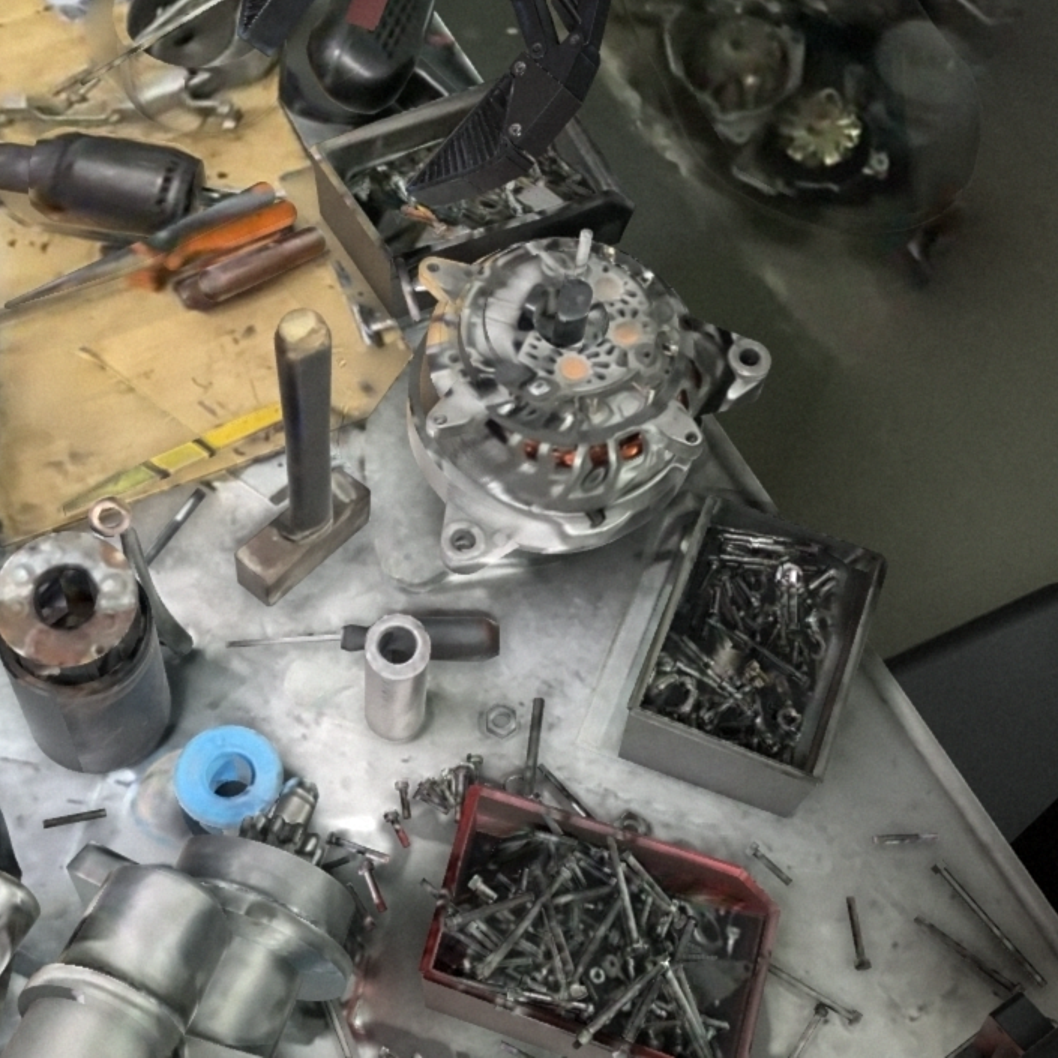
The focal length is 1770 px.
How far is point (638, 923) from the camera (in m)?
0.841
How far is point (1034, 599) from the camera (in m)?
1.714
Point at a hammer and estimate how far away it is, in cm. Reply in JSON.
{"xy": [267, 562], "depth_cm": 95.1}
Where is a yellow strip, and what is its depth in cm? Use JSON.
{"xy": [216, 438], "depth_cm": 101.7}
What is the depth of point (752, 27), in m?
2.130
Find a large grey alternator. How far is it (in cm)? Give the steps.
Location: (538, 363)
Edge pixels: (406, 424), (766, 349)
Span in pixels = √((766 - 406)² + (424 - 349)²) = 368 px
Actual span ≈ 18.8 cm
Distance = focal length · actual span / span in pixels = 1770 · 18.8 / 368 = 90.4 cm
